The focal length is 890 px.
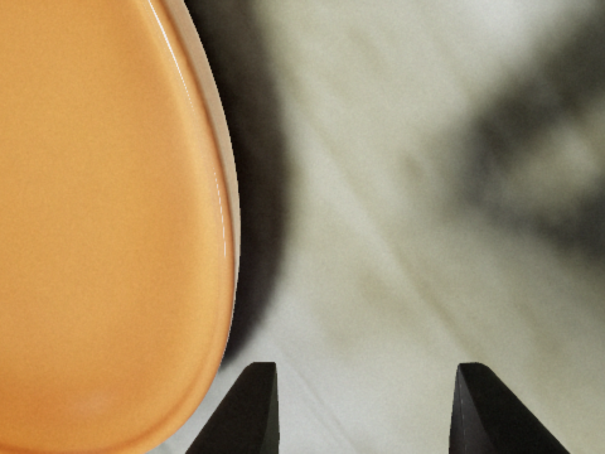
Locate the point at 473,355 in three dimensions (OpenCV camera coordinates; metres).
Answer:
(0.027, 0.020, 0.139)

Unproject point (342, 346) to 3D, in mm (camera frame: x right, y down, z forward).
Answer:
(7, 20, 152)

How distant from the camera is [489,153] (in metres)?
0.119

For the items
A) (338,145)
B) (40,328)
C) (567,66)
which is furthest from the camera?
(40,328)

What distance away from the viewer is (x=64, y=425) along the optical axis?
18.1 centimetres

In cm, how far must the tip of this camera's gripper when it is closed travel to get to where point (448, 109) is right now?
4.1

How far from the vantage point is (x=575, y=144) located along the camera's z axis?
11.3 centimetres

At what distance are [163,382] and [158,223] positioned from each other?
0.096 ft

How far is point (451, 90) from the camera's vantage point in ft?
0.384

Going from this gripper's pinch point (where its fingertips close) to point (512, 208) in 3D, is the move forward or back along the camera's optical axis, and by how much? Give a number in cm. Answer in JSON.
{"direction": "forward", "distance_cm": 2.1}

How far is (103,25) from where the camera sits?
0.133m

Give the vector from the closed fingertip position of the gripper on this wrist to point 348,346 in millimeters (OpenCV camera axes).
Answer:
(1, 0, 49)

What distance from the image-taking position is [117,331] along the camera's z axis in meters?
0.170

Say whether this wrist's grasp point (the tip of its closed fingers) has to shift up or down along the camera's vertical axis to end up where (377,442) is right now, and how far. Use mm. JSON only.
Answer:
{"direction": "down", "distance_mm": 19}

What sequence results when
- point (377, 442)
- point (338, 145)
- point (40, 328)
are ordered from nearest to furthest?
point (338, 145) → point (377, 442) → point (40, 328)

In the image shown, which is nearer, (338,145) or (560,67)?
(560,67)

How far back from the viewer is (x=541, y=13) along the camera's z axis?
0.106m

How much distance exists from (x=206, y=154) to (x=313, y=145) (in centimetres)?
2.1

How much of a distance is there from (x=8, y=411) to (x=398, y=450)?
0.086 metres

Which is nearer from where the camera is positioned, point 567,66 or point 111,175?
point 567,66

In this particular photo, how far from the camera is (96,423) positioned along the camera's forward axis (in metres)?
0.175

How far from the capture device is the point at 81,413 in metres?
0.179

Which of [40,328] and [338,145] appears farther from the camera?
[40,328]

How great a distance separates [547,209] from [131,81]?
0.064 m

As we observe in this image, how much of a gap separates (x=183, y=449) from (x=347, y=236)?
7.6 cm

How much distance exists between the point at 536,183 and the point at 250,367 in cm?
4.8

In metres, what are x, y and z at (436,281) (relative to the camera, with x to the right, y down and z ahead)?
(0.020, 0.008, 0.135)
